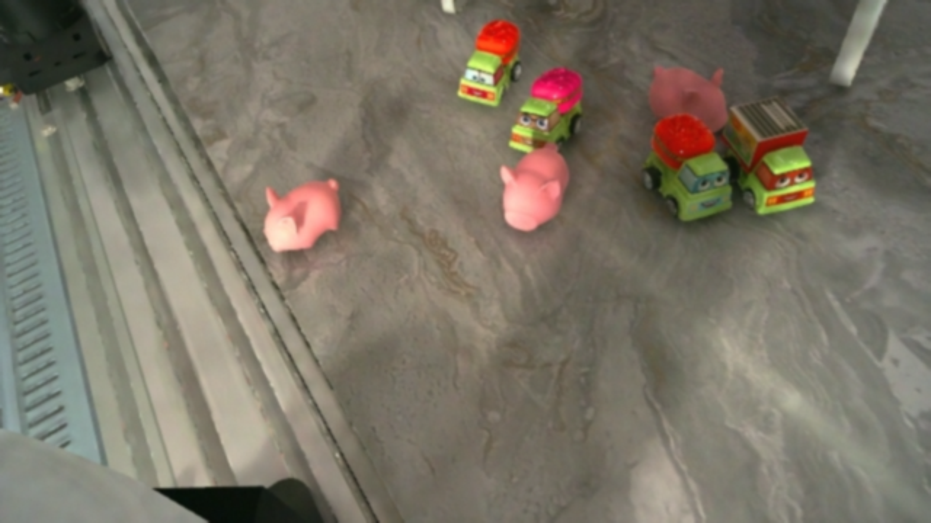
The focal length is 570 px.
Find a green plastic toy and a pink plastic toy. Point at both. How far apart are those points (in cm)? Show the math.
Green plastic toy: at (707, 192), depth ≈ 28.7 cm
Pink plastic toy: at (537, 173), depth ≈ 30.0 cm
Difference in the image plane ≈ 8.4 cm
Depth difference = 30.0 - 28.7 = 1.3 cm
Distance = sqrt(difference in the image plane^2 + depth difference^2) = sqrt(8.4^2 + 1.3^2) = 8.5 cm
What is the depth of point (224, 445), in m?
0.262
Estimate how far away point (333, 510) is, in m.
0.237
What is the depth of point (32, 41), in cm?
48.4
